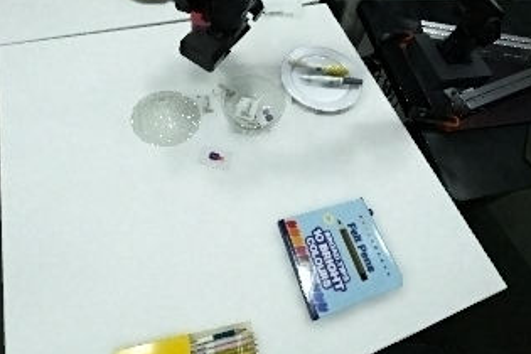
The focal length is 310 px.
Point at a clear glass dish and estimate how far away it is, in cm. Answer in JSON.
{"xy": [169, 125], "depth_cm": 57.5}
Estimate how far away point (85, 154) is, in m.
0.552
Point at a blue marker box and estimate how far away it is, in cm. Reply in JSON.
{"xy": [334, 265], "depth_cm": 50.4}
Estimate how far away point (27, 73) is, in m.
0.612
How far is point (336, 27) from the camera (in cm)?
79.6
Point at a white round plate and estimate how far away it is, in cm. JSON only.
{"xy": [314, 98], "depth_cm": 67.8}
